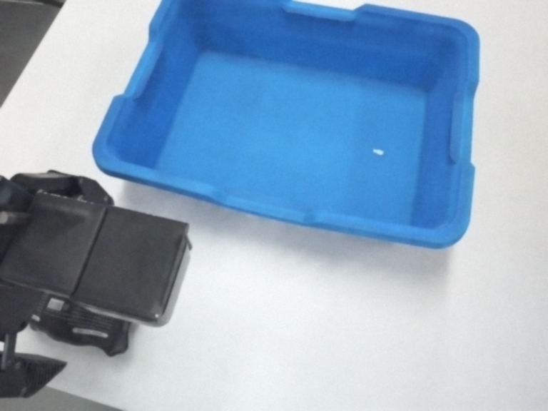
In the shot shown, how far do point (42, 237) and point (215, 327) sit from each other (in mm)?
220

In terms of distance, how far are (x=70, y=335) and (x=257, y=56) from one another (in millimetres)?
349

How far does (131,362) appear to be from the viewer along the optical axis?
359 mm

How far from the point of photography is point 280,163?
1.414 ft

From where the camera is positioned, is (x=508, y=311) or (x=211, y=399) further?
(x=508, y=311)

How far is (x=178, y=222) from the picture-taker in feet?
0.600

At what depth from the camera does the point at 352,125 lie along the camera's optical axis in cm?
44.8

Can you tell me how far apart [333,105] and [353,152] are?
0.062 meters

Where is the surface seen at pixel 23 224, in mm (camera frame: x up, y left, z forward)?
(-8, 107, 176)

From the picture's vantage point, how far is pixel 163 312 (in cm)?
17.5

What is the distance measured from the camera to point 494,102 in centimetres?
45.9

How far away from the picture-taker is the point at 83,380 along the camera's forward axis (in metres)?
0.354

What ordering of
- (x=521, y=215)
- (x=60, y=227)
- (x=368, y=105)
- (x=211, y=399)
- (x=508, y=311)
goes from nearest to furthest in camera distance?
(x=60, y=227)
(x=211, y=399)
(x=508, y=311)
(x=521, y=215)
(x=368, y=105)

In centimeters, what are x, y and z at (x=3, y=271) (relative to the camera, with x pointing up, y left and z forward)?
(-2.7, 11.2, 17.1)

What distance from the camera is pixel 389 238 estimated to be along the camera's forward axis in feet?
1.052

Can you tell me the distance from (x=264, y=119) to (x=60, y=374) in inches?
12.30

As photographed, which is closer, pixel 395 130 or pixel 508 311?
pixel 508 311

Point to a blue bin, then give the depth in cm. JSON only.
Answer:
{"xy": [255, 135], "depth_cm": 44.5}
